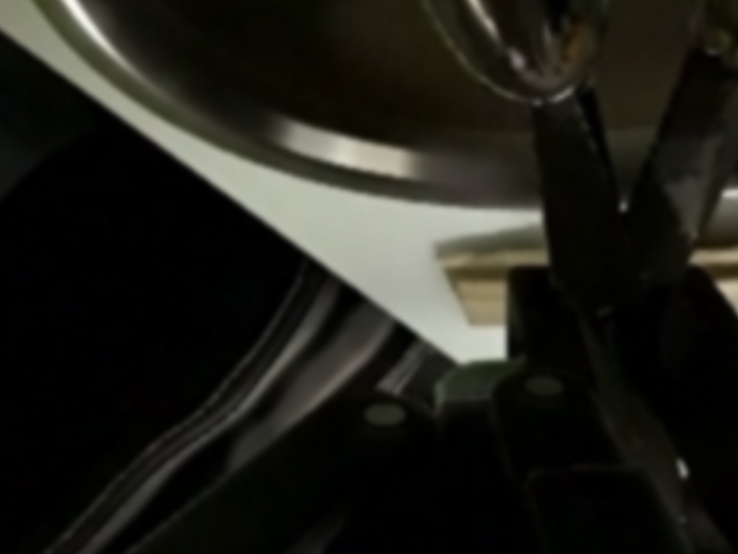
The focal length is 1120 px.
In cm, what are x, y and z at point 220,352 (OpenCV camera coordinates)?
(-9.9, 5.0, 75.1)

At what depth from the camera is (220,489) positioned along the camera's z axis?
108 millimetres

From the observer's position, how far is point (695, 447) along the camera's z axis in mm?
149

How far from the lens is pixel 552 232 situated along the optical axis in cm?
14.5

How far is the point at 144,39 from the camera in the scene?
17.9cm

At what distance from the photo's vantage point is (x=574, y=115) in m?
0.14

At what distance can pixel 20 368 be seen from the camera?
74.7 centimetres

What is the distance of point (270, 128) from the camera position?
206mm

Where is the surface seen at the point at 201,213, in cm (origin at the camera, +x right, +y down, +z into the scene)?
(-11.0, -4.2, 73.3)

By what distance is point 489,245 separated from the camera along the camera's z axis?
543 mm

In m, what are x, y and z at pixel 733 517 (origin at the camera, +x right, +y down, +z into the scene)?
(0.043, 0.029, 0.134)

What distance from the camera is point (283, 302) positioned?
748 millimetres

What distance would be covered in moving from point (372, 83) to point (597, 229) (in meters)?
0.09
